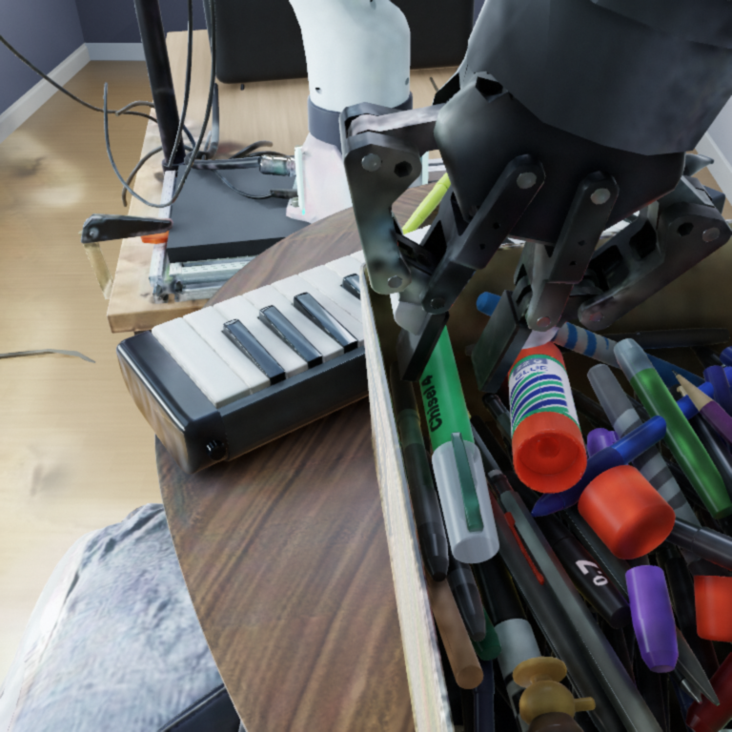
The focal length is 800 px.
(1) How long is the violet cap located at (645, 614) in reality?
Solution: 0.033 m
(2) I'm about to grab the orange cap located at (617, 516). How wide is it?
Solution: 0.033 m
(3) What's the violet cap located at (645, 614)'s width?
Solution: 0.013 m
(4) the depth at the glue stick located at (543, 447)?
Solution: 0.306 m
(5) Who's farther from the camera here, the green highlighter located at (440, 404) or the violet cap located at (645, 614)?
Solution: the green highlighter
